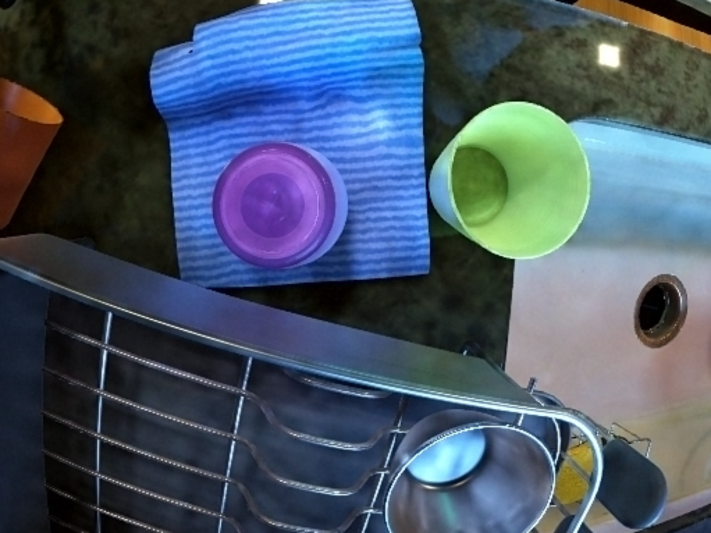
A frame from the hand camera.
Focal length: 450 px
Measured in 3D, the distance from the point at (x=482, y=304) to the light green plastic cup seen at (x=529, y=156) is 4 in.
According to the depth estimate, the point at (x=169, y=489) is 11 in from the camera.
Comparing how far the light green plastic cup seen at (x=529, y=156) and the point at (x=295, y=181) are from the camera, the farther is the light green plastic cup seen at (x=529, y=156).
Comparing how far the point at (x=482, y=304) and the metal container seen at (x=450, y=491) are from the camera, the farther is the point at (x=482, y=304).
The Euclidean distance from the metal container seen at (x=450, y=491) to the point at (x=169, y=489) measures 8 in.
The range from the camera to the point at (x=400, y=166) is 11 in.
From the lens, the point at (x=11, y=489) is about 7 in away.
